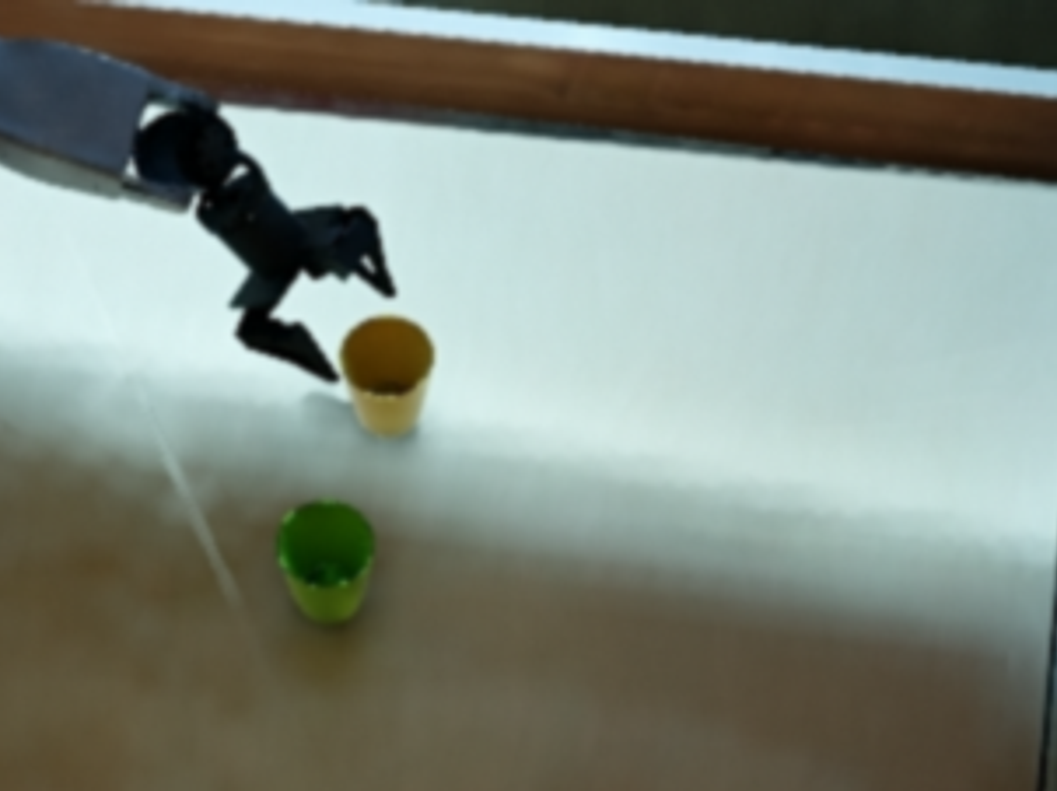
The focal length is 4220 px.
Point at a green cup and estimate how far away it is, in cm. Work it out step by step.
Location: (327, 572)
Edges: (325, 501), (325, 622)
Apparent size = 622 - 501 = 121 px
Real size ≈ 9.7 cm
Distance = focal length * real size / apparent size = 4220 * 9.7 / 121 = 338.3 cm
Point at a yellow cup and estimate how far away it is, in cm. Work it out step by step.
Location: (386, 372)
Edges: (386, 315), (386, 437)
Apparent size = 437 - 315 = 122 px
Real size ≈ 10.0 cm
Distance = focal length * real size / apparent size = 4220 * 10.0 / 122 = 345.9 cm
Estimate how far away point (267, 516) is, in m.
3.420
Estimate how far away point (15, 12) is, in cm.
362.0
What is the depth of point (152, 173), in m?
3.289
